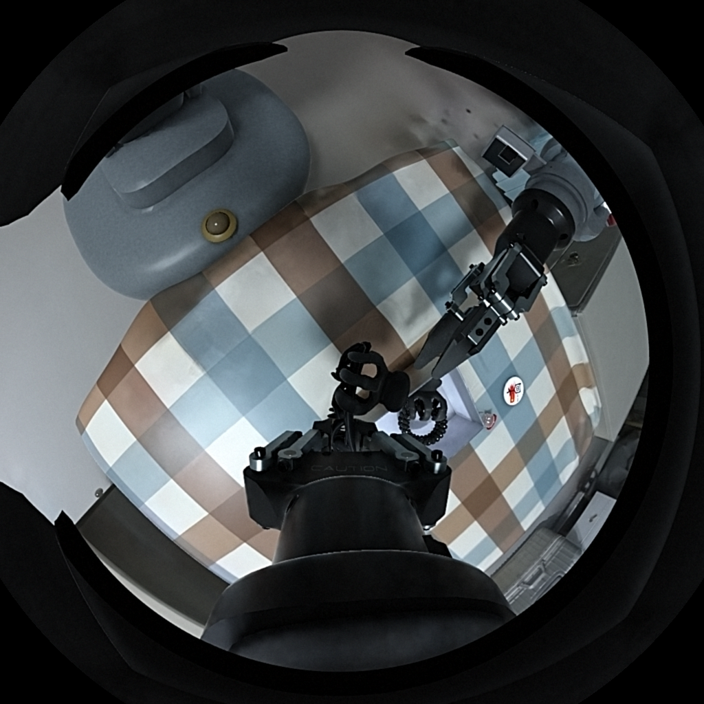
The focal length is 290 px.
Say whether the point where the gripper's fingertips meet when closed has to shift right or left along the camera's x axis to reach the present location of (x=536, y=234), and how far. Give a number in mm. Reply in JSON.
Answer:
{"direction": "right", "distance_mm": 163}

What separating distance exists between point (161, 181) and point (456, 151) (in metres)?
0.471

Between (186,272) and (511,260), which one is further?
(186,272)

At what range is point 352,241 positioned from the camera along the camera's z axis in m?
0.320

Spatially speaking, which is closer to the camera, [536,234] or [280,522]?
[280,522]

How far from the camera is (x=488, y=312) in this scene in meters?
0.182

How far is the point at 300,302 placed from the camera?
31.0 centimetres

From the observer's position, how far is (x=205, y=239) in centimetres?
42.8

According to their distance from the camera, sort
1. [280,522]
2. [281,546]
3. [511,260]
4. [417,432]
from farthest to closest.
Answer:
1. [417,432]
2. [511,260]
3. [280,522]
4. [281,546]

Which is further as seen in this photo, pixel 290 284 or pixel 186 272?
pixel 186 272

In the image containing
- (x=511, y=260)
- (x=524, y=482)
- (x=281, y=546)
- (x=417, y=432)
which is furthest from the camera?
(x=524, y=482)

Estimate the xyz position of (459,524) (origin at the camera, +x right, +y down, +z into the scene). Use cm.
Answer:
(17.7, 28.3, 39.3)

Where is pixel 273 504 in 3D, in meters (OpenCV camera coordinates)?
(-0.030, 0.059, 0.098)

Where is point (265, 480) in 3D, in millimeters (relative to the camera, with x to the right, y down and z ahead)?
(-35, 52, 106)

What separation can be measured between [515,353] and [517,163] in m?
0.278

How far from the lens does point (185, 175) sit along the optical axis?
37.3 cm

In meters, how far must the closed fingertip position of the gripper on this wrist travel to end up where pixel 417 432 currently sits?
0.159

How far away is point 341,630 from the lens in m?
0.027

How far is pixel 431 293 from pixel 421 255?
0.051 meters

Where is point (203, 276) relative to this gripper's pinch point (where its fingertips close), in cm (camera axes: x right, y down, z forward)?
(-15.5, -13.9, 4.7)

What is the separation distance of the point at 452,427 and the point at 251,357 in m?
0.258

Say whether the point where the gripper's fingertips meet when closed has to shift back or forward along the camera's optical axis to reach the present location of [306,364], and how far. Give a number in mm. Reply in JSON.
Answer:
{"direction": "forward", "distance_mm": 84}

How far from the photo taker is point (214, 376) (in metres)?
0.291

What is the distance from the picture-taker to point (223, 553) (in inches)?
11.81

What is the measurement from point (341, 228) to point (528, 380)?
364mm

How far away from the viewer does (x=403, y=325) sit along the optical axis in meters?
0.342

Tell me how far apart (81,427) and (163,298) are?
210 millimetres
